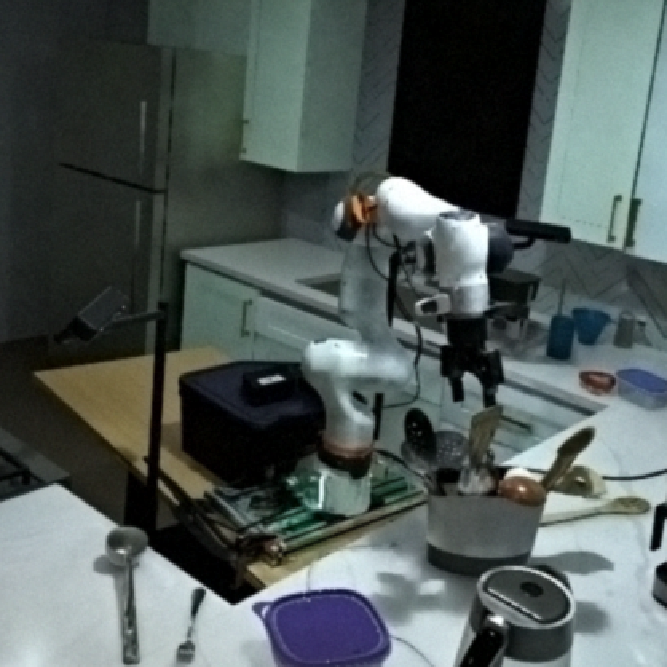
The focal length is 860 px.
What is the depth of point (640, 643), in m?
1.360
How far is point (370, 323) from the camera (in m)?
1.910
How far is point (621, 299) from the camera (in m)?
3.011
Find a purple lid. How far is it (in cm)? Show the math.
Pixel: (302, 639)
Opposite edges: (269, 639), (382, 620)
Size in pixels = √((382 - 269)² + (639 - 620)²) = 115 px
True size ≈ 16.8 cm
Depth = focal length × true size / size in pixels = 860 × 16.8 / 115 = 125.6 cm
